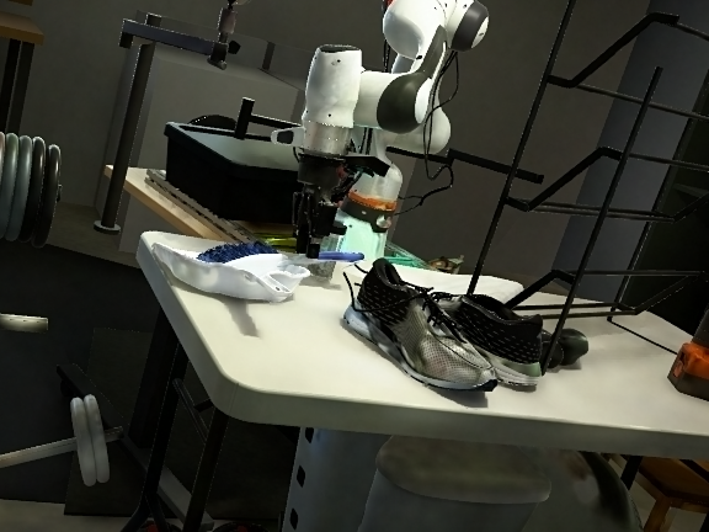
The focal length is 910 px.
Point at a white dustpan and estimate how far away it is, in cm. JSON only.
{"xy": [187, 265], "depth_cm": 141.2}
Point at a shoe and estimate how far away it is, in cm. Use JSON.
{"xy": [380, 319], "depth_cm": 138.5}
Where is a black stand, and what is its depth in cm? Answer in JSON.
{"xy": [617, 154], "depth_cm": 134.2}
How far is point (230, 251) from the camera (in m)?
1.51
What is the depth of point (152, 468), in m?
1.64
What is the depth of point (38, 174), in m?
1.04
